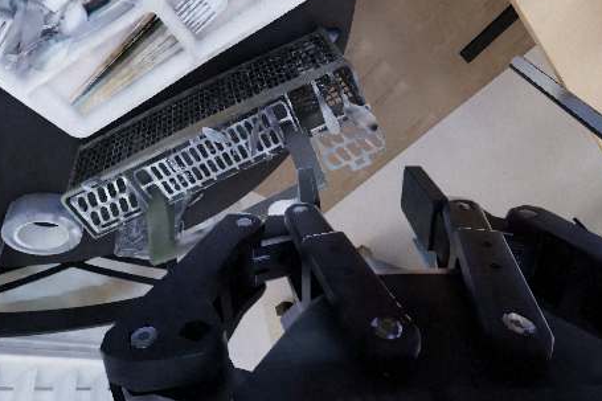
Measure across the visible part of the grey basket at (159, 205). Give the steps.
True span ≈ 45.8 cm
Edge pixels: (79, 222), (360, 89)
Span in pixels = √((360 - 79)² + (222 - 89)²) = 311 px
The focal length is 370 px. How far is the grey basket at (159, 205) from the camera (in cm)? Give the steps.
Depth = focal length × true span / span in pixels = 370 × 45.8 / 311 = 54.5 cm
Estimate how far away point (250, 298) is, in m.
0.117
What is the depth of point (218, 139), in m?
0.474
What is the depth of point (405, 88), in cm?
169.3
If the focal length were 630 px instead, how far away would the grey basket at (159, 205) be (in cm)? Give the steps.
Depth = focal length × true span / span in pixels = 630 × 45.8 / 311 = 92.8 cm
